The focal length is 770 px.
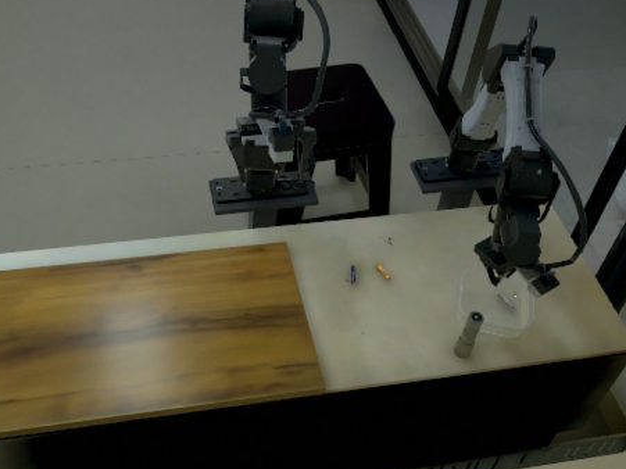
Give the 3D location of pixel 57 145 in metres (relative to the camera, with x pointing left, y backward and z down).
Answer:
(0.795, -2.370, -0.279)

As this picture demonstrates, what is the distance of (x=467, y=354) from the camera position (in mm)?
1411

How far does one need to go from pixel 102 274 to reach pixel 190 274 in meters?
0.17

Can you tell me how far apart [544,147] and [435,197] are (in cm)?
110.3

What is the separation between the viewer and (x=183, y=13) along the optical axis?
2948mm

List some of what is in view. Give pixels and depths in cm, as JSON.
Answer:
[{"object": "grey flashlight", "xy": [465, 339], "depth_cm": 138.6}]

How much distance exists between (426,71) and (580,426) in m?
1.48

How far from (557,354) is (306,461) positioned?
1.715 feet

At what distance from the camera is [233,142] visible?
1204 mm

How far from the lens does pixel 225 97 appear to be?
2.61m

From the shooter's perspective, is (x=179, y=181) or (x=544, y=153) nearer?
(x=544, y=153)

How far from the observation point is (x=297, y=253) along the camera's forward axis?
1.56 m

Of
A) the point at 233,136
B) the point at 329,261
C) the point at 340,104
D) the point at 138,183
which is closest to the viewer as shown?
the point at 233,136

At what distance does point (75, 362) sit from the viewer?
4.312 feet

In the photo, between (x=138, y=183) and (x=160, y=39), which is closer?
(x=138, y=183)

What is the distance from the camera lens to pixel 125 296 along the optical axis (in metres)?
1.42

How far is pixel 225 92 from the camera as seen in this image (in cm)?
262.9

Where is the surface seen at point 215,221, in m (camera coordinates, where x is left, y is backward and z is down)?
(0.279, -2.208, -0.038)
